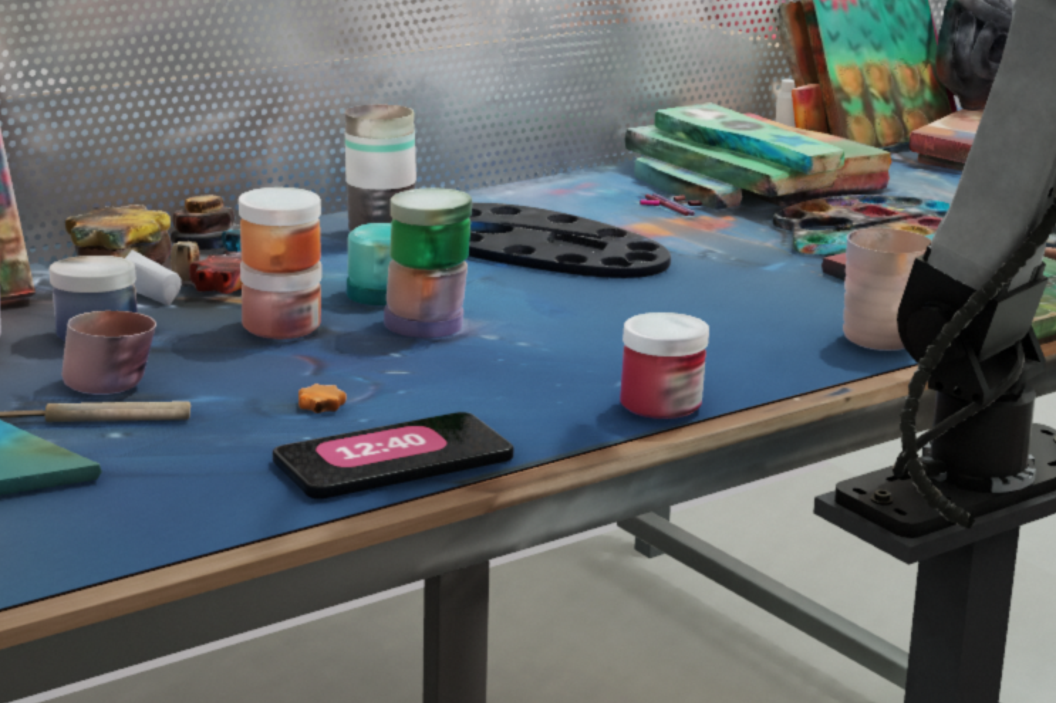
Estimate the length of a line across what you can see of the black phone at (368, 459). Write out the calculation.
True size ~ 15.2 cm
Opposite edges: (285, 475), (500, 434)
Size in the image = sqrt((500 - 285)**2 + (475 - 434)**2) = 219 px
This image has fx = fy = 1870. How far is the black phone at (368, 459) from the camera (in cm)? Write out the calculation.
Depth = focal length * true size / size in the image = 1870 * 15.2 / 219 = 129.8 cm
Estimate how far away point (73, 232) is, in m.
1.596
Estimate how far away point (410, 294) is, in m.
1.465
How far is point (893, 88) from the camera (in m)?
2.074
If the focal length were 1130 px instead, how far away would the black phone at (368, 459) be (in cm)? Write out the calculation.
Depth = focal length * true size / size in the image = 1130 * 15.2 / 219 = 78.4 cm
